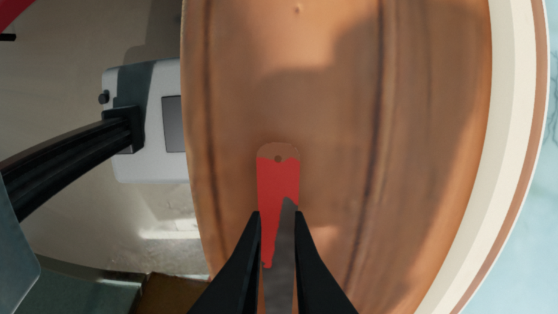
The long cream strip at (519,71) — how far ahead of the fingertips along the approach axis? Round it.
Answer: About 3 cm
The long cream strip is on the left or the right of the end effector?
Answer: Right
